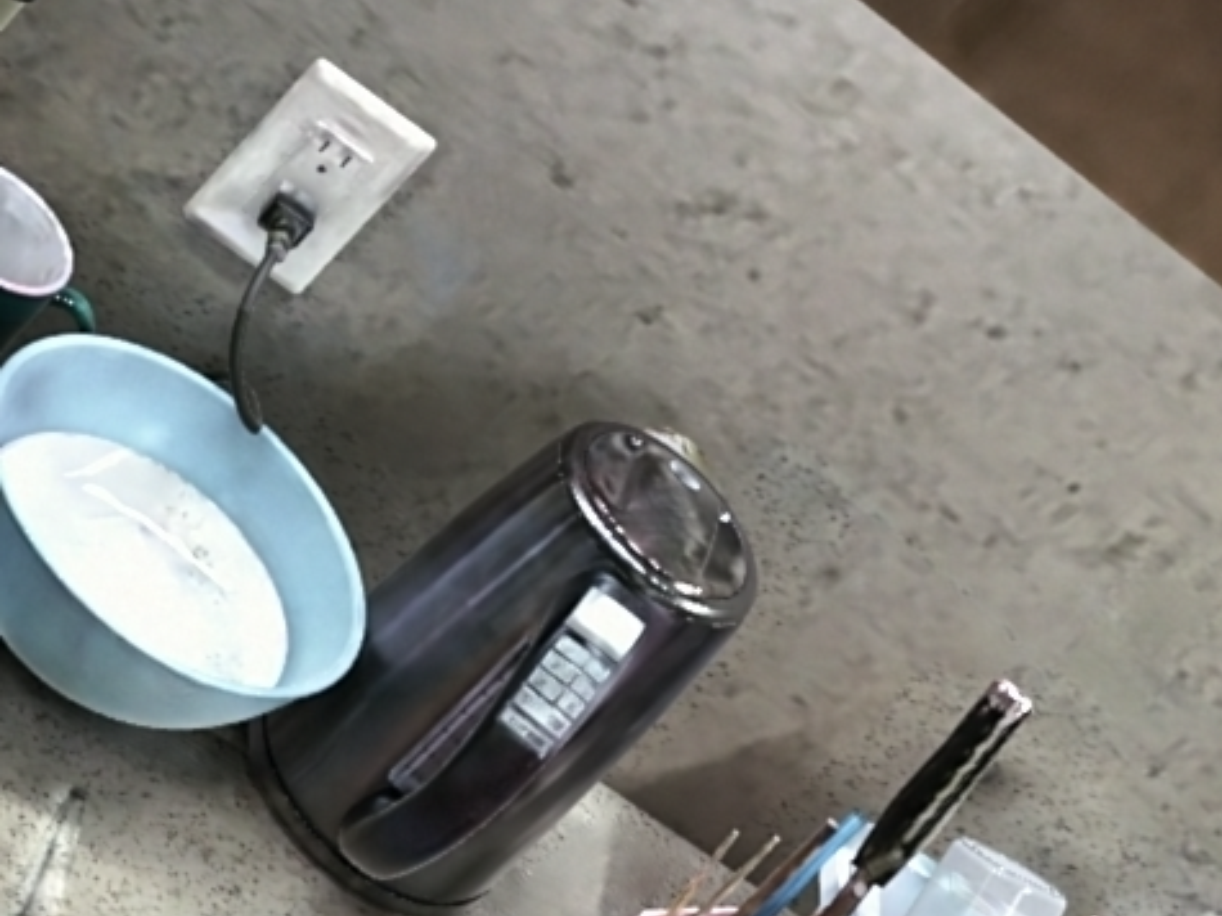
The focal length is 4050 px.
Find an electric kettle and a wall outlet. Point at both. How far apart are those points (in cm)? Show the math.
Electric kettle: at (492, 760), depth ≈ 188.8 cm
Wall outlet: at (346, 135), depth ≈ 197.6 cm
Gap in the image plane ≈ 31.5 cm
Depth gap = 197.6 − 188.8 = 8.8 cm
Distance = √(gap in the image plane² + depth gap²) = √(31.5² + 8.8²) = 32.7 cm
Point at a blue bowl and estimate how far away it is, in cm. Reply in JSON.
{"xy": [178, 410], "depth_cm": 203.3}
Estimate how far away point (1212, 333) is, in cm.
203.5
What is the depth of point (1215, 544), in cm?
211.9
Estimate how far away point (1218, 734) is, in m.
2.201
